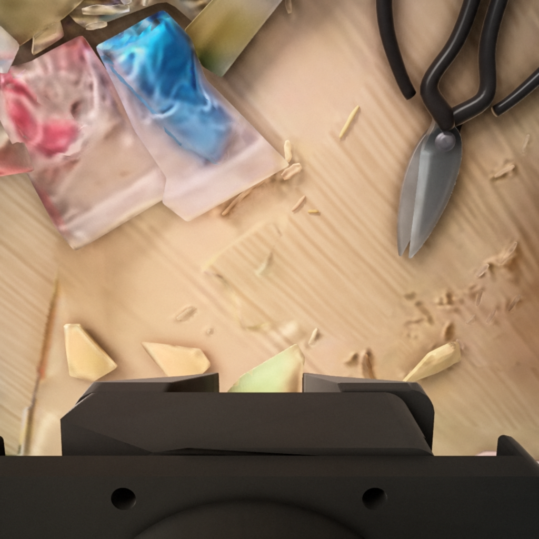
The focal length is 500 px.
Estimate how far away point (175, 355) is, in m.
0.263
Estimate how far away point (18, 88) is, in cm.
18.6
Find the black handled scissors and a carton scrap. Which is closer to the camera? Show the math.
Black handled scissors: at (421, 200), depth ≈ 22.5 cm
Carton scrap: at (437, 362), depth ≈ 25.4 cm
Compare the depths: 22.5 < 25.4
Closer: black handled scissors
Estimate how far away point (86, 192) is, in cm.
21.8
